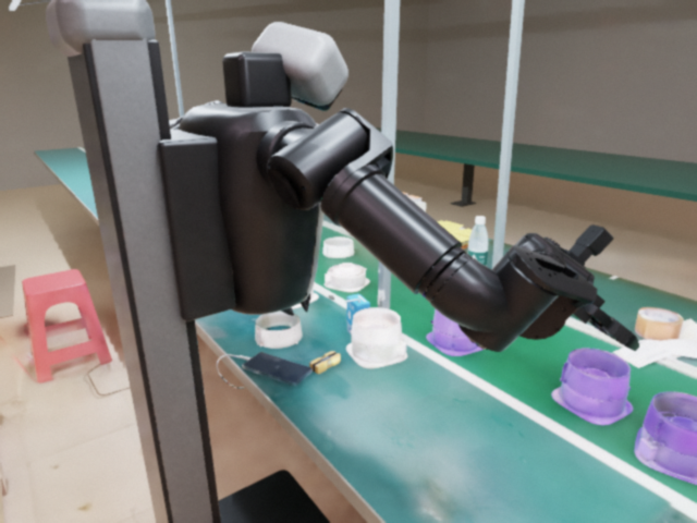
the white ring at (282, 339) distance from lens: 1.27 m.
the purple plastic component at (607, 385) distance from lens: 0.98 m.
the red plastic stool at (66, 281) distance from lens: 2.49 m.
the dark phone at (263, 365) distance from lens: 1.18 m.
the spot at (97, 340) distance from lens: 2.56 m.
the spot at (496, 318) distance from lens: 0.57 m.
